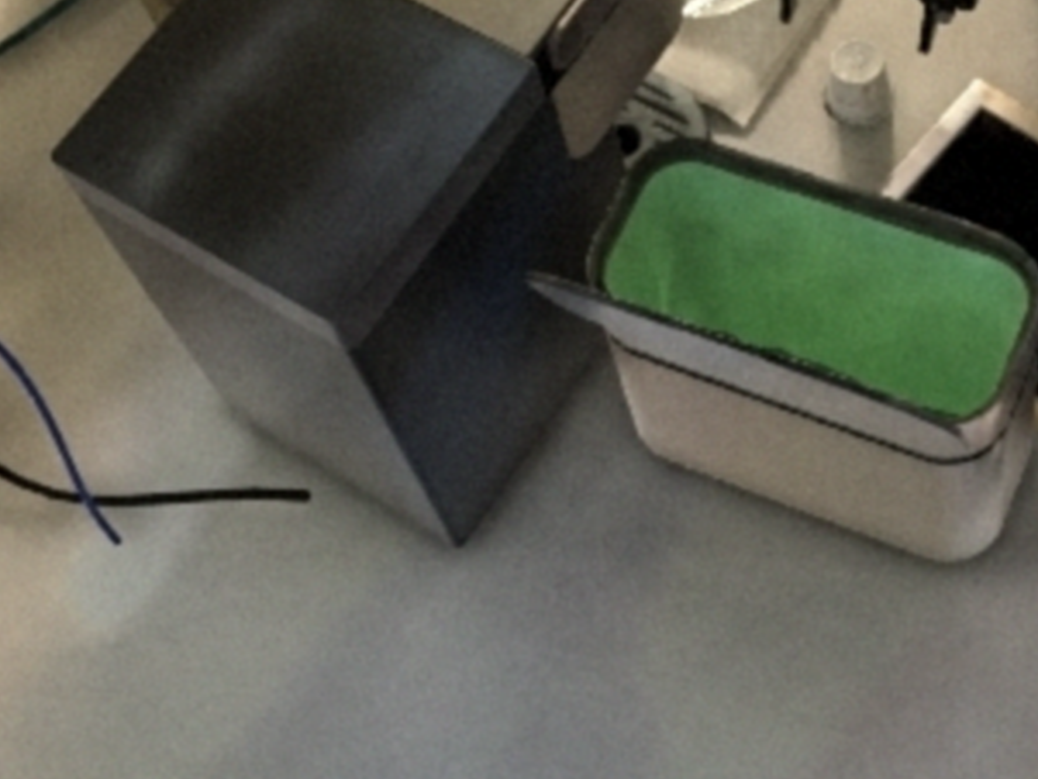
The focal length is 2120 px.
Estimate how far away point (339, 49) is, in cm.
113.8
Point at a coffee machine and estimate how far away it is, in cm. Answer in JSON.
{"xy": [332, 205], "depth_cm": 108.9}
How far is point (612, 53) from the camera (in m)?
1.191
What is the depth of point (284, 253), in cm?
107.9
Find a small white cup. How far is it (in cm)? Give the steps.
Position in the image: (846, 87)
Endpoints: (860, 42), (860, 126)
Apparent size = 126 - 42 = 84 px
Physical size ≈ 5.9 cm
Depth = focal length × physical size / apparent size = 2120 × 5.9 / 84 = 148.9 cm
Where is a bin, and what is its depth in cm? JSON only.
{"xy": [701, 284], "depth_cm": 132.1}
